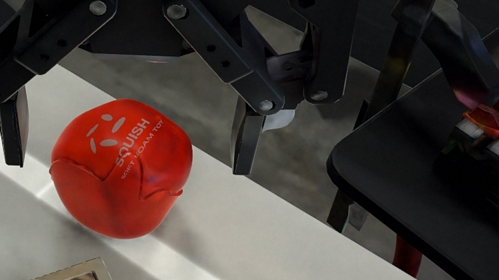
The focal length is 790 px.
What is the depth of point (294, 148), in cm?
158.5
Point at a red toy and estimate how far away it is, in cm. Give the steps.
Position in the image: (118, 167)
Edge pixels: (79, 222), (158, 111)
Size in pixels = √((158 − 79)² + (222 − 111)²) = 136 px
Physical size ≈ 5.8 cm
Depth = focal length × physical size / size in pixels = 790 × 5.8 / 136 = 33.7 cm
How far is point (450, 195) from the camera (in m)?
0.512
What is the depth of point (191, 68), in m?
1.716
